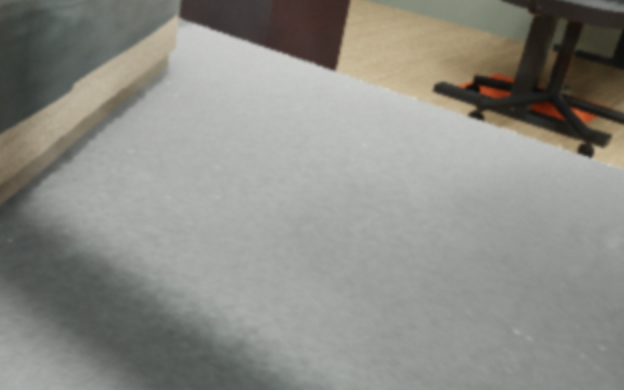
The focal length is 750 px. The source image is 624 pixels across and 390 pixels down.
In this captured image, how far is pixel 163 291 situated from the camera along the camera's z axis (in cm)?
21.9

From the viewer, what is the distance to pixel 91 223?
0.246m

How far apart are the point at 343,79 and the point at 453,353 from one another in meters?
0.262

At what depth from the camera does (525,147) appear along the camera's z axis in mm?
398

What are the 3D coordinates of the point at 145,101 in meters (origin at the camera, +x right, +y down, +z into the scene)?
(-0.083, -0.047, 0.361)

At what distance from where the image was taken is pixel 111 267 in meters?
0.224

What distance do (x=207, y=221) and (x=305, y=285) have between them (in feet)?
0.153

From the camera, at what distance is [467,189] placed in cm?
33.3

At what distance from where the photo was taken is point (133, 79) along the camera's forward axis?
1.150ft

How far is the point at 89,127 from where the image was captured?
31.5 centimetres

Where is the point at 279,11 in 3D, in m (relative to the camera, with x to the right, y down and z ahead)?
(-0.032, -0.175, 0.705)

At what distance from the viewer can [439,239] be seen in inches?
11.21

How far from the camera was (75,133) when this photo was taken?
30.0 centimetres

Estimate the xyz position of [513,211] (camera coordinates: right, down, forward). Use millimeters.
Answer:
(80, 6, 321)

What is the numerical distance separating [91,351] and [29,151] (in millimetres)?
92
